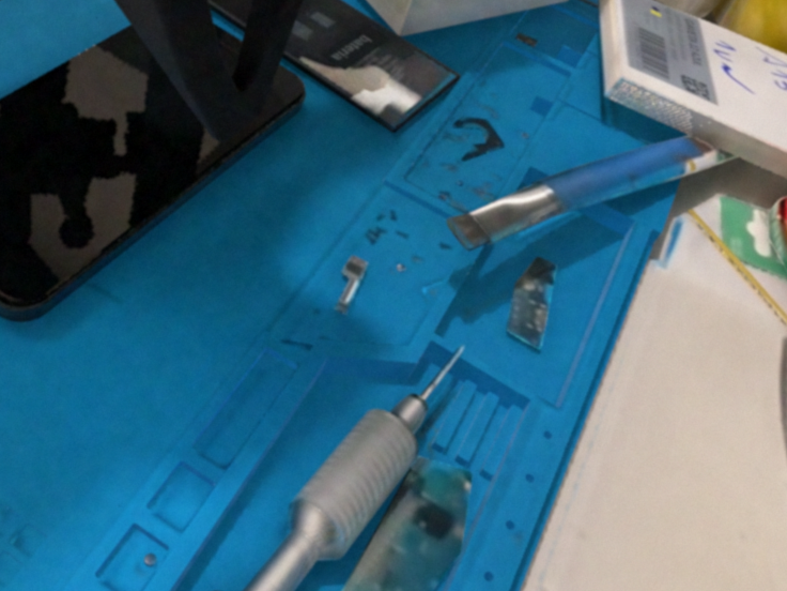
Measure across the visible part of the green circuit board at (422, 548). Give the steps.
Real span: about 1.9 cm
Opposite edges: (378, 524), (451, 564)
Span in the image = sqrt((451 - 378)^2 + (564 - 524)^2) = 83 px
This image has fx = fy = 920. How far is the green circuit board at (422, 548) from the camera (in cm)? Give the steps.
Distance from the camera = focal length * real span / span in the image = 920 * 1.9 / 83 = 21.1 cm
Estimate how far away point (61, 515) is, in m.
0.212
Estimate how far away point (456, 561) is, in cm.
22.0
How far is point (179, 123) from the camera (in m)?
0.298
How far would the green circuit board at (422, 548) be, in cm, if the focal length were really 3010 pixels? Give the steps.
Distance from the camera = focal length * real span / span in the image = 3010 * 1.9 / 83 = 68.9 cm
